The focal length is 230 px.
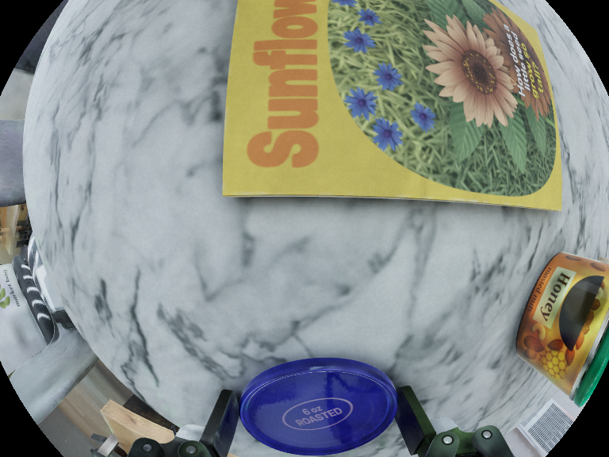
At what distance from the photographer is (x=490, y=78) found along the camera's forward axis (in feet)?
0.215

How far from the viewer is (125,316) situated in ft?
0.300

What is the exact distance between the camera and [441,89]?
0.068 metres

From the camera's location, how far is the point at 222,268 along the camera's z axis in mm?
88

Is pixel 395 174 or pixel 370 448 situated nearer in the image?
pixel 395 174

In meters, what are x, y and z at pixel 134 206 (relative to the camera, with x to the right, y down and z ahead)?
(-0.079, -0.010, 0.085)

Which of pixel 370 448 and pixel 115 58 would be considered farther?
pixel 370 448

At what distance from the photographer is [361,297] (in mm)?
89

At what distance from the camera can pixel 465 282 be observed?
0.089 m

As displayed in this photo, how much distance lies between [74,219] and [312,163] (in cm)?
13.9

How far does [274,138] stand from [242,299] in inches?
2.52

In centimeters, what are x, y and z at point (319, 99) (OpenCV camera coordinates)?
(0.5, -4.4, 7.0)

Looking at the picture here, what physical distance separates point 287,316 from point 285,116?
0.077 metres

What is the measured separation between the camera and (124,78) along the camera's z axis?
7.8 cm

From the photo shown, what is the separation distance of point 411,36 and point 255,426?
20.6 centimetres

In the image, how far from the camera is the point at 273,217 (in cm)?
8.6
